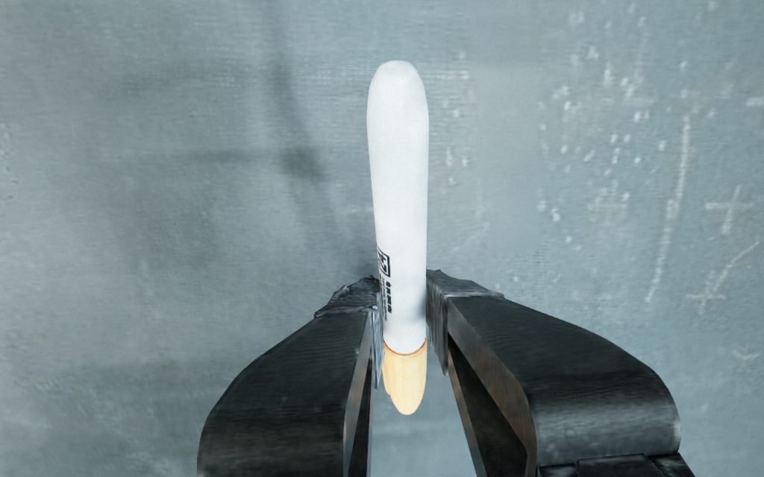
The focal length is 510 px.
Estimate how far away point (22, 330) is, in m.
0.200
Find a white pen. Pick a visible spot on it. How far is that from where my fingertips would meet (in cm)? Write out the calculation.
Where the fingertips would meet: at (399, 281), depth ~ 14.7 cm
White pen: at (396, 189), depth ~ 9.6 cm
Ahead = object depth - fingertip depth = 9.6 - 14.7 = -5.1 cm
Right of the fingertips ~ -0.2 cm
Down from the fingertips ~ -2.2 cm
Straight-line distance = sqrt(ahead**2 + right**2 + down**2) = sqrt((-5.1)**2 + (-0.2)**2 + (-2.2)**2) = 5.6 cm
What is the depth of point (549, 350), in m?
0.081
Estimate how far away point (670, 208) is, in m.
0.195
